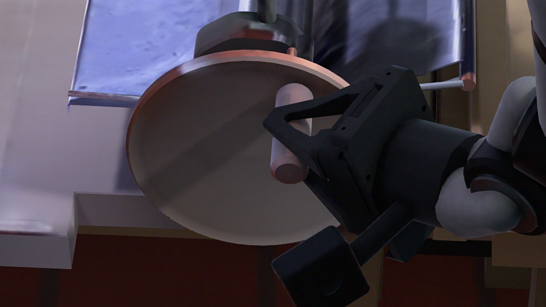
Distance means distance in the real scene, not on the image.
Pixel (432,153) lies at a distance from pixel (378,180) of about 0.04 metres.
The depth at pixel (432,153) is 1.19 metres.
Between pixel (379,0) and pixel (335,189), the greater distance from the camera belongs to pixel (379,0).
